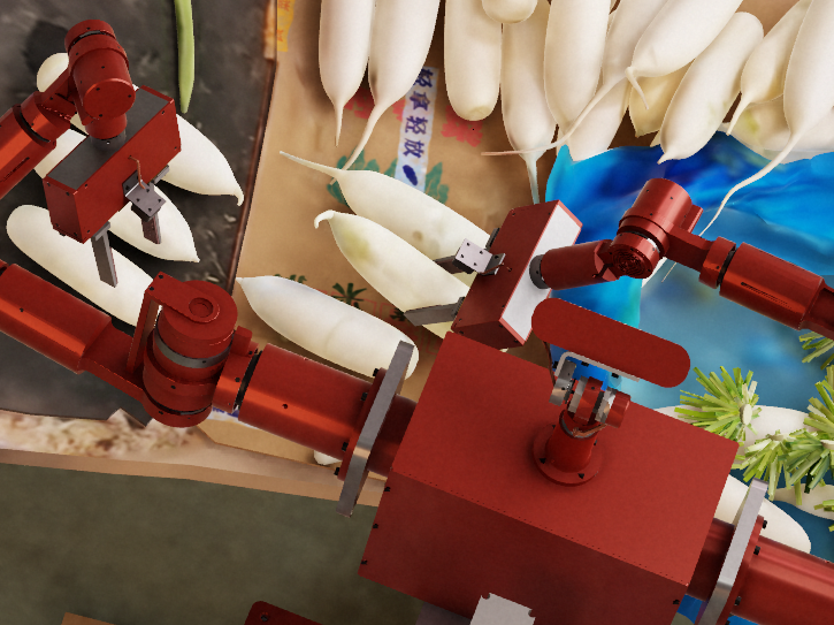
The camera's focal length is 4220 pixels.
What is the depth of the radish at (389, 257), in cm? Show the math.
Real span ≈ 5.9 cm
Edge pixels: (370, 285), (403, 239)
Span in the image = sqrt((403 - 370)^2 + (285 - 239)^2) = 57 px
Depth = focal length * real span / span in the image = 4220 * 5.9 / 57 = 436.8 cm
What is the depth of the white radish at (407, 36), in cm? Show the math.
Real span ≈ 6.6 cm
Edge pixels: (372, 29), (431, 41)
Span in the image = sqrt((431 - 372)^2 + (41 - 29)^2) = 60 px
Depth = focal length * real span / span in the image = 4220 * 6.6 / 60 = 464.2 cm
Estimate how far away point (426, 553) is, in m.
4.110
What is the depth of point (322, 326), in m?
4.457
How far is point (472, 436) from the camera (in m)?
4.033
